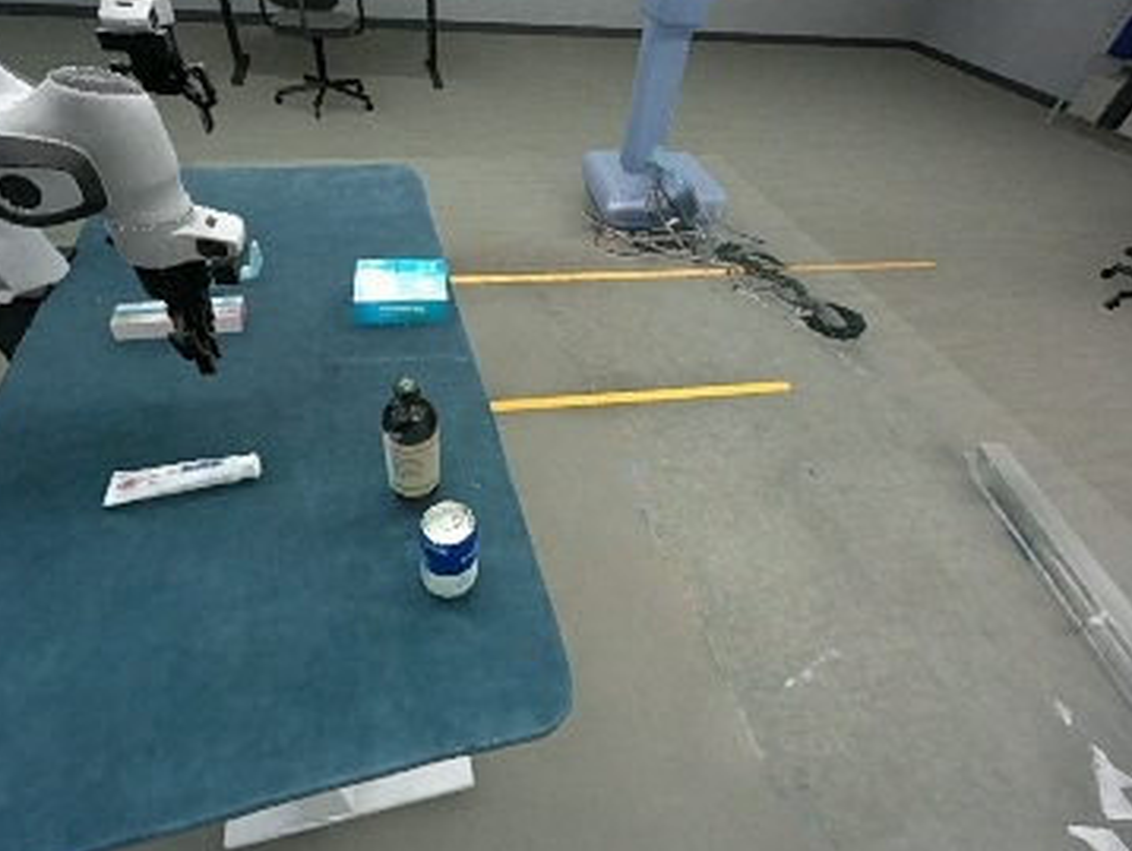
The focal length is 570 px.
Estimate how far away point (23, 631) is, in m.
0.613
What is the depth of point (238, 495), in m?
0.754
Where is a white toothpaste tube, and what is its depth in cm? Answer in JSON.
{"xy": [128, 491], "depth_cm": 72.7}
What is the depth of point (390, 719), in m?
0.582
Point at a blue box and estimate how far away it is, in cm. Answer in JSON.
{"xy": [390, 289], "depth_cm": 102.4}
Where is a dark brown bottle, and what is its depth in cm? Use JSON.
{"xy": [409, 453], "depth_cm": 68.1}
